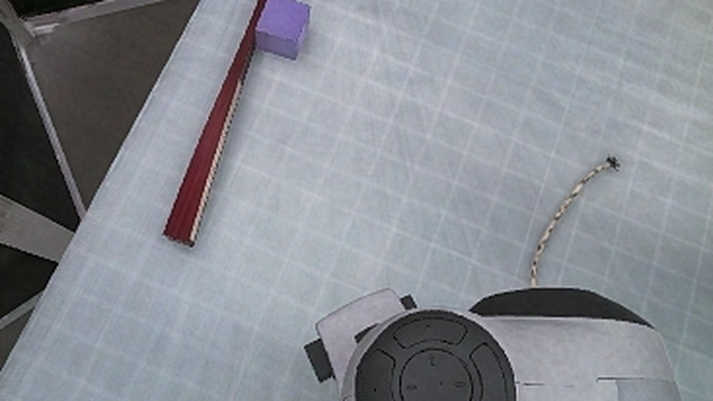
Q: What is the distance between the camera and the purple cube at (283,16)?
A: 680 mm.
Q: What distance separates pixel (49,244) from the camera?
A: 1079 mm.
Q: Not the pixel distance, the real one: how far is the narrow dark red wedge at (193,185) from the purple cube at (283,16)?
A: 220 mm.
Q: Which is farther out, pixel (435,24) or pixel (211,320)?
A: Pixel (435,24).
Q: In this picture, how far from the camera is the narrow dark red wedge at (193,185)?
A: 638 mm.
